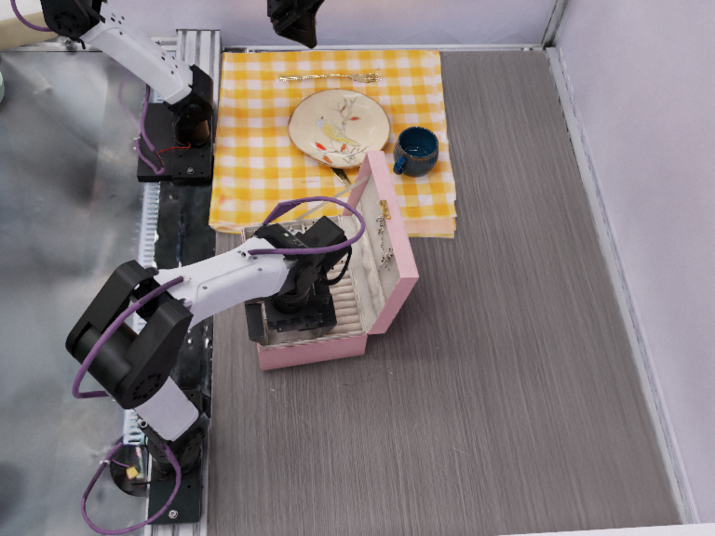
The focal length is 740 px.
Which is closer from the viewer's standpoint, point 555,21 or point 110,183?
point 110,183

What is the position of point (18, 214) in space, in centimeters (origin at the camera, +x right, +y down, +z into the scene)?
(-60.8, -9.6, 131.7)

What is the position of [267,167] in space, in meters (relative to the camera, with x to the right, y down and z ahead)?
(-0.171, -0.192, 1.398)

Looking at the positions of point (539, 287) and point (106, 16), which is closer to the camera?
point (106, 16)

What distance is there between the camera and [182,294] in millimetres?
755

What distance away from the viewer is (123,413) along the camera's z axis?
1.143 metres

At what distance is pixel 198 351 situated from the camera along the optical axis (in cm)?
120.2

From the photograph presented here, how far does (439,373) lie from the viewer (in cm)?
120.9

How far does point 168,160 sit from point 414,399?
63.6 cm

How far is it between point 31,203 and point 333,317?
63.2 cm

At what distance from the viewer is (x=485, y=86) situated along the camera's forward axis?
154.5 cm

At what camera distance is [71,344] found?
75.7cm

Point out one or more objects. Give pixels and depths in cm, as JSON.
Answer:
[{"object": "beige plate", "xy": [311, 127], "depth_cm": 144.5}, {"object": "dark blue mug", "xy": [420, 151], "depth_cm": 142.9}]

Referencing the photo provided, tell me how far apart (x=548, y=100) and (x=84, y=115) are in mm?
941

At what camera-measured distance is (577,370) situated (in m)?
1.227

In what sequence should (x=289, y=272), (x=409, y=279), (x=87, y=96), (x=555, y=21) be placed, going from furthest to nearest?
(x=555, y=21) > (x=87, y=96) > (x=409, y=279) > (x=289, y=272)

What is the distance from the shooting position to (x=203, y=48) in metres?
1.552

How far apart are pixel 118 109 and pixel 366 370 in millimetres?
730
